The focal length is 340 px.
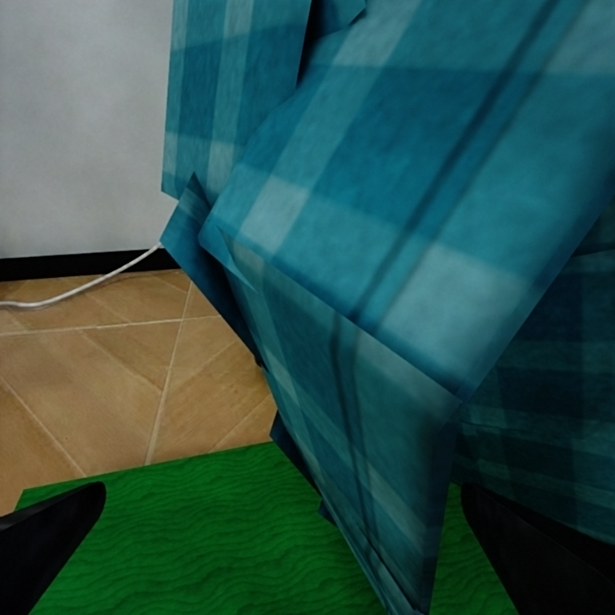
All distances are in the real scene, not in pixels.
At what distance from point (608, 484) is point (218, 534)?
284mm

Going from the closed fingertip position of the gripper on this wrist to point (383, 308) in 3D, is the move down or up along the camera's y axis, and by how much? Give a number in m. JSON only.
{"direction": "up", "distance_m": 0.038}

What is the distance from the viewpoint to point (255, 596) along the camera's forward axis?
259 mm

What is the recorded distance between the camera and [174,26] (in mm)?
112

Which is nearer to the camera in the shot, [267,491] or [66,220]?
[267,491]

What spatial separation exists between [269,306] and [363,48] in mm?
53

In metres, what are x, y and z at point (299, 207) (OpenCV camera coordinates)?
(-0.002, -0.019, 0.064)

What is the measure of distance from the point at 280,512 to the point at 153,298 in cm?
60.8

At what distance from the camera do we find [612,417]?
0.395 feet

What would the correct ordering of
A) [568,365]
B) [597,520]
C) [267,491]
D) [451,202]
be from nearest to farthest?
1. [451,202]
2. [568,365]
3. [597,520]
4. [267,491]

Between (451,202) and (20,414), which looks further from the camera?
(20,414)

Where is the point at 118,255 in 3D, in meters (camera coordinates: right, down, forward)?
(-0.474, -0.130, 0.847)

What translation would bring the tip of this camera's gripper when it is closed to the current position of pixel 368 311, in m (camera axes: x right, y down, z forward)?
(0.014, -0.038, -0.026)

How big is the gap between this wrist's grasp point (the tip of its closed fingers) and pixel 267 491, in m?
0.286

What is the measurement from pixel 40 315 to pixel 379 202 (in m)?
0.886

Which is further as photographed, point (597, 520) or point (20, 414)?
point (20, 414)

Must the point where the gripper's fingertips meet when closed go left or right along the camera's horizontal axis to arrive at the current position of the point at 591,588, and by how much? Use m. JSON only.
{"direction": "right", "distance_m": 0.038}

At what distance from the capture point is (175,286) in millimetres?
818

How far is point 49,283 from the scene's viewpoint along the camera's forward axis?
832mm

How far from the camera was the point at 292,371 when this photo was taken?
0.075 metres

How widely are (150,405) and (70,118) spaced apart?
608 mm

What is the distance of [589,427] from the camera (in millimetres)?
128

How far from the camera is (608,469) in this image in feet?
0.443

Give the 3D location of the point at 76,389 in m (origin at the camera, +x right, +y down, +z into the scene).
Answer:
(-0.376, 0.134, 0.549)

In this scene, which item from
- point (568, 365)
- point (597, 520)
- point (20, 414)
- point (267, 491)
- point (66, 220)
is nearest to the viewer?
point (568, 365)

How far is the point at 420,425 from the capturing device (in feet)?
0.121

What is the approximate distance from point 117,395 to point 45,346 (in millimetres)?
227
